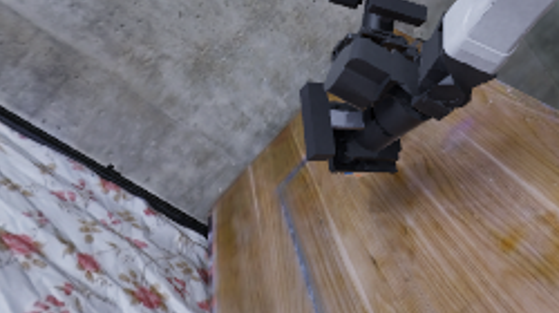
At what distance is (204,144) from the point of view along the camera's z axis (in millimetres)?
1212

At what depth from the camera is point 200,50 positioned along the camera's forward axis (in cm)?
107.8

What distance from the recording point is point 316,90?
48.7 centimetres

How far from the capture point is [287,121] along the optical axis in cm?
121.3

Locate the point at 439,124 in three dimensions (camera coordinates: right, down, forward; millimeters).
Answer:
(288, -60, 712)

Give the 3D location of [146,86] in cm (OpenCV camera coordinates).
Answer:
(-33.3, -19.0, 110.7)

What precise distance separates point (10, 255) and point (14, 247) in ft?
0.074

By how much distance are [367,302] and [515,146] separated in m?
0.314

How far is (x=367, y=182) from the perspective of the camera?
784 millimetres

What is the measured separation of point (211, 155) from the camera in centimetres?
123.2

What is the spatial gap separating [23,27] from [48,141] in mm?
278

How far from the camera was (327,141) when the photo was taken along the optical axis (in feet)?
1.544

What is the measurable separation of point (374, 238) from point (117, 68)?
763mm

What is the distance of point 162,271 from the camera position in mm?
979

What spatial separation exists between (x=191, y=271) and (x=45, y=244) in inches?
13.07

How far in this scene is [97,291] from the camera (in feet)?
2.703

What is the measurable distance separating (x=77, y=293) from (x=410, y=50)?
69.0 cm

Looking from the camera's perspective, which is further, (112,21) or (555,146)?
(112,21)

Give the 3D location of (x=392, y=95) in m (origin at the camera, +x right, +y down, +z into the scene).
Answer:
(0.122, -0.067, 0.426)
